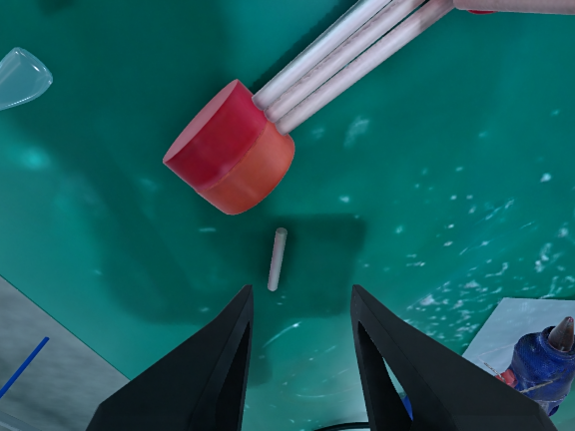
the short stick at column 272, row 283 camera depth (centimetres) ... 15.6
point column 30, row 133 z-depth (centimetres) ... 11.1
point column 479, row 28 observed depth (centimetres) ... 9.4
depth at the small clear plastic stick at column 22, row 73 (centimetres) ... 9.3
